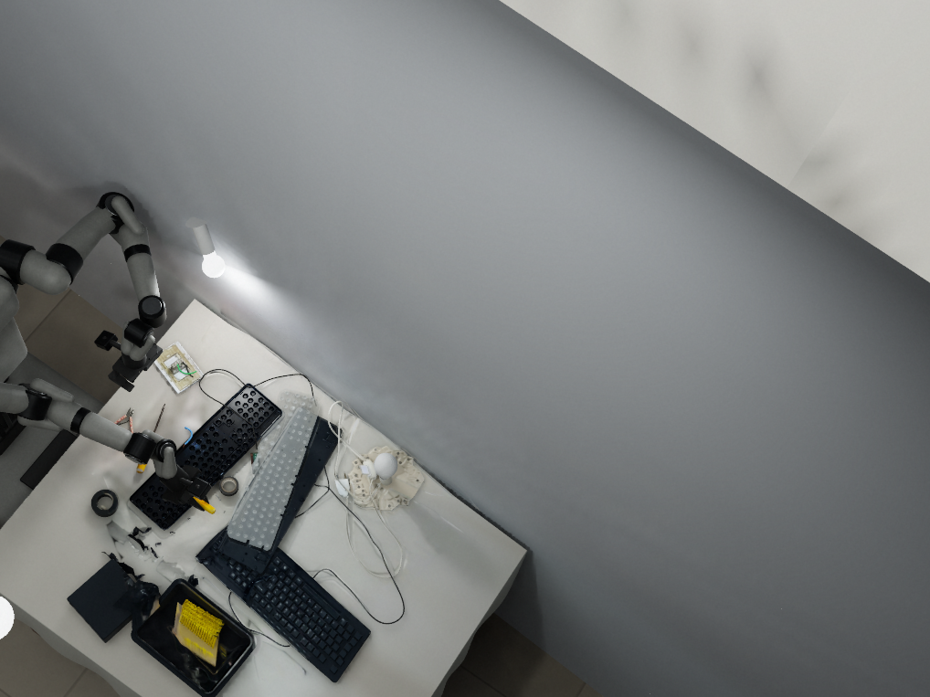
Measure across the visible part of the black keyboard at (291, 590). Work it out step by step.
Real size ≈ 15.8 cm
Opposite edges: (264, 621), (307, 573)
Size in the image = √((307 - 264)² + (621 - 573)²) = 64 px
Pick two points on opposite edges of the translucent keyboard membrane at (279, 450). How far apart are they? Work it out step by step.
Real size ≈ 41.7 cm
Opposite edges: (248, 539), (301, 392)
Size in the image = √((301 - 248)² + (539 - 392)²) = 156 px
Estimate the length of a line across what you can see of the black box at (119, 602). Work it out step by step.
Real size ≈ 17.7 cm
Opposite edges: (92, 575), (141, 625)
Size in the image = √((141 - 92)² + (625 - 575)²) = 70 px
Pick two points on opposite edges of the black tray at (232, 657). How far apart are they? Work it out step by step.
Real size ≈ 24.8 cm
Opposite edges: (157, 608), (235, 671)
Size in the image = √((235 - 157)² + (671 - 608)²) = 100 px
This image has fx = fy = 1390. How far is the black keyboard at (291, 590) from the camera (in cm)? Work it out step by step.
Depth = focal length × real size / size in the image = 1390 × 15.8 / 64 = 343.2 cm
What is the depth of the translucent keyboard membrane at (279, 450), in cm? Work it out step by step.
Depth = focal length × real size / size in the image = 1390 × 41.7 / 156 = 371.6 cm
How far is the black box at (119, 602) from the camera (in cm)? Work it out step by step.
Depth = focal length × real size / size in the image = 1390 × 17.7 / 70 = 351.5 cm
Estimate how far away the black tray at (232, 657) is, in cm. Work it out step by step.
Depth = focal length × real size / size in the image = 1390 × 24.8 / 100 = 344.7 cm
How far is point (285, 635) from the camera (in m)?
3.371
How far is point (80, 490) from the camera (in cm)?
349.9
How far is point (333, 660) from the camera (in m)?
3.351
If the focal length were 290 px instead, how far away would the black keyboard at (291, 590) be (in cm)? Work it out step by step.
Depth = focal length × real size / size in the image = 290 × 15.8 / 64 = 71.6 cm
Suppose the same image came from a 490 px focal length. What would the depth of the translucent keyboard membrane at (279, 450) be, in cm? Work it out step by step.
Depth = focal length × real size / size in the image = 490 × 41.7 / 156 = 131.0 cm
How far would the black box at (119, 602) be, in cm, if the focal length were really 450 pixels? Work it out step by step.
Depth = focal length × real size / size in the image = 450 × 17.7 / 70 = 113.8 cm
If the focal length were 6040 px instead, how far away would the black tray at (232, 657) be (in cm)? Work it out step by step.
Depth = focal length × real size / size in the image = 6040 × 24.8 / 100 = 1497.9 cm
